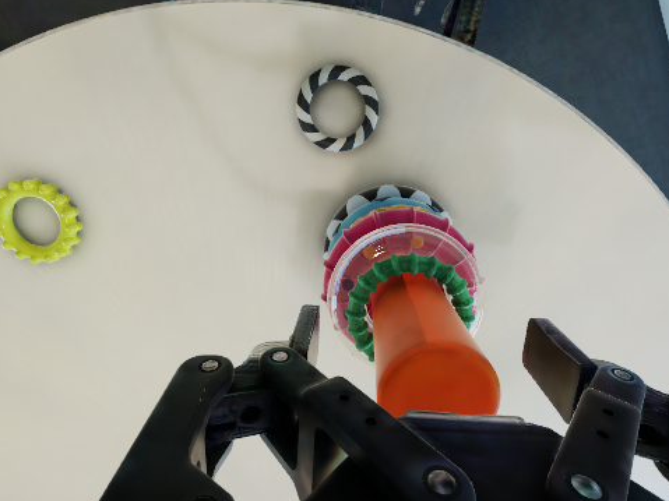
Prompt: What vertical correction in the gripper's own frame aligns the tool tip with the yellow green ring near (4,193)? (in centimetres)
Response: up: 3.9 cm

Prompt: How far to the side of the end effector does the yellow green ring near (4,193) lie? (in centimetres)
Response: left: 30.0 cm

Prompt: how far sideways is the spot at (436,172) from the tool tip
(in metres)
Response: right: 0.034 m

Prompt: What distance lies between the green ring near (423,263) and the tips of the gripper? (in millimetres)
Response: around 25 mm

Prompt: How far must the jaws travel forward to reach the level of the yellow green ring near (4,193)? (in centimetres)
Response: around 13.2 cm

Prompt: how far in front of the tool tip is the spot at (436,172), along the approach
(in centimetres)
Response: around 14.2 cm

